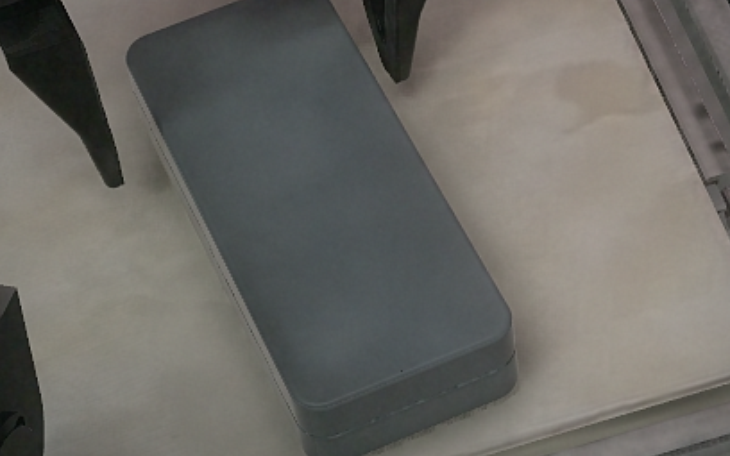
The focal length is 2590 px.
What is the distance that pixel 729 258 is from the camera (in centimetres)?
78.9

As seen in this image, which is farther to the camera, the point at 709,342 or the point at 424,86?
the point at 424,86

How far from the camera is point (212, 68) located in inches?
32.18

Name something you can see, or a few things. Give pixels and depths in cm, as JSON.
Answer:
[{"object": "flat gray block", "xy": [256, 131], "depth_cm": 79.9}]

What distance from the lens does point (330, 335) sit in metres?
0.75

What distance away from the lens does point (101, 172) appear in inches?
31.54

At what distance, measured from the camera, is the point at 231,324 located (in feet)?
2.61

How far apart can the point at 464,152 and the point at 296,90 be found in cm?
6.0

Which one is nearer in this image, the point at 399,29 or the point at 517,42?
the point at 399,29

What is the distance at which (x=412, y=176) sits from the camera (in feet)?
2.56

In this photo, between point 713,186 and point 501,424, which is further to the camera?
point 713,186

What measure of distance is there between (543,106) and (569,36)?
0.03m

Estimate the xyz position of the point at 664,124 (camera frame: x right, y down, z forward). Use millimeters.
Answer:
(96, -33, 825)

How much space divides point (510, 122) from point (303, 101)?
0.07 m

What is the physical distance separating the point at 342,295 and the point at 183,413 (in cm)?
6.3

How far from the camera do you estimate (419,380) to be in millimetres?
740

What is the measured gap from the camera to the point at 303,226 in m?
0.77

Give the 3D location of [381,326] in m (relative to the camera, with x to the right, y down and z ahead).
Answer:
(0.005, 0.028, 0.747)
